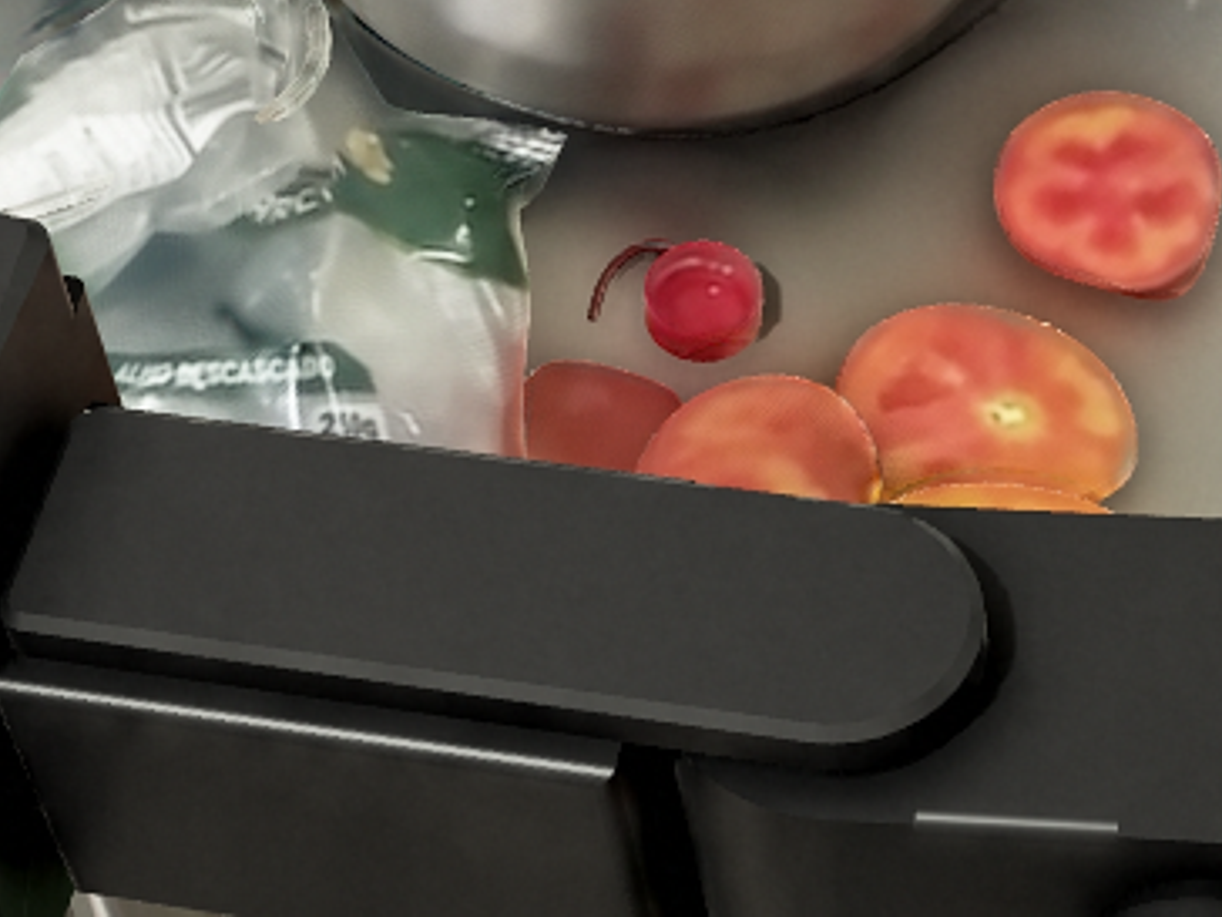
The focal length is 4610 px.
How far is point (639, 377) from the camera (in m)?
1.112
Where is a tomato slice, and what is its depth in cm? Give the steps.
Location: (1136, 166)
Opposite edges: (997, 154), (1218, 221)
Span in pixels = √((1218 − 997)² + (221 − 154)²) = 231 px
True span ≈ 5.7 cm
Distance = focal length × true span / span in pixels = 4610 × 5.7 / 231 = 113.8 cm
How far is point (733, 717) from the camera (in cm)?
67.3
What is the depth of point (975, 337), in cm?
111.6
